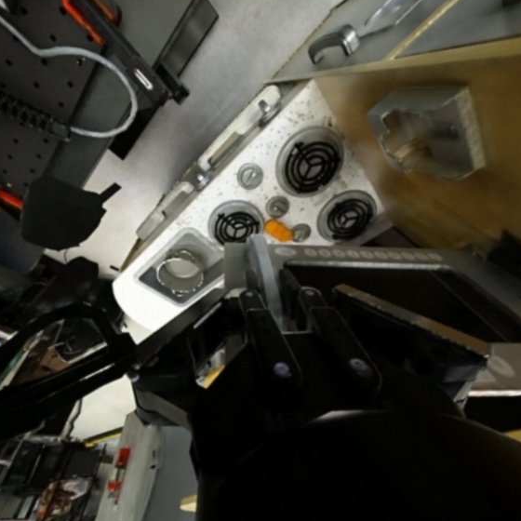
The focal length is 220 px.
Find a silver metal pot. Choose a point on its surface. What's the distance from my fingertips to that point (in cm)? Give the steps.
Where the fingertips would meet: pixel (266, 280), depth ≈ 17.1 cm
Silver metal pot: pixel (178, 264), depth ≈ 67.1 cm
Forward = object depth − fingertip depth = 67.1 − 17.1 = 50.0 cm
Right of the fingertips ≈ -19.6 cm
Down from the fingertips ≈ 0.6 cm
Distance = √(forward² + right² + down²) = √(50.0² + (-19.6)² + 0.6²) = 53.7 cm
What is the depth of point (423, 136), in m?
0.214
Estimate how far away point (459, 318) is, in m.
0.194
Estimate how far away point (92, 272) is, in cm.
123.1
